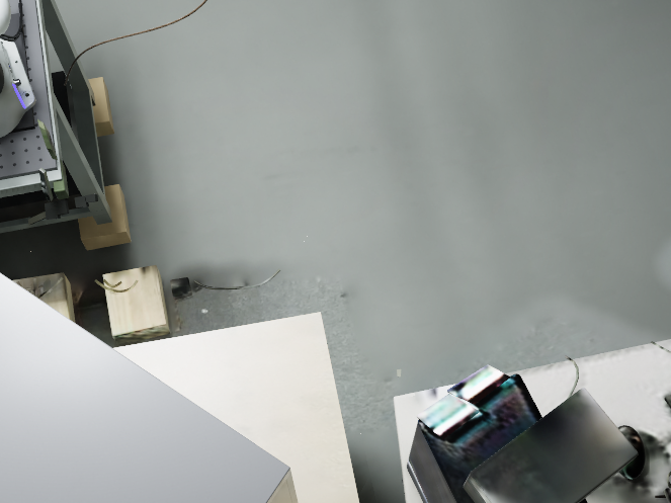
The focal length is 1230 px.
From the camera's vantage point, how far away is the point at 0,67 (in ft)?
7.61

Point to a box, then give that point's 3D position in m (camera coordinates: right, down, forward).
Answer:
(537, 467), at (0.303, 0.323, 1.834)

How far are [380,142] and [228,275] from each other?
22.34 inches

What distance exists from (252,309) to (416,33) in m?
0.95

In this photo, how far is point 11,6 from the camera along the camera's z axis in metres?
2.52

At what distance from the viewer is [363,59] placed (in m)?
3.50

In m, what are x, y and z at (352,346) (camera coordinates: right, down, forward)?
(0.045, 0.248, 3.199)

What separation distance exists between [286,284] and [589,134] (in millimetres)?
948

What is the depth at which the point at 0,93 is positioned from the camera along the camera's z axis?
2.33 m

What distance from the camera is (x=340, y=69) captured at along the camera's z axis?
3.49 meters

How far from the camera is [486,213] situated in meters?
3.33

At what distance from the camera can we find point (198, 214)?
10.935 ft

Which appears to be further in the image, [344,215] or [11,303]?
[344,215]

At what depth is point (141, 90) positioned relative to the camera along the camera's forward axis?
3466 mm

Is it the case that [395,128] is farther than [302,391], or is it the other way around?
[395,128]

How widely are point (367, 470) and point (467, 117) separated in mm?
1027

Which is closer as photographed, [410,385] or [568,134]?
[410,385]

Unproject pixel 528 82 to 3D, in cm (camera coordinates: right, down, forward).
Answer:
(54.9, -48.0, 346.8)
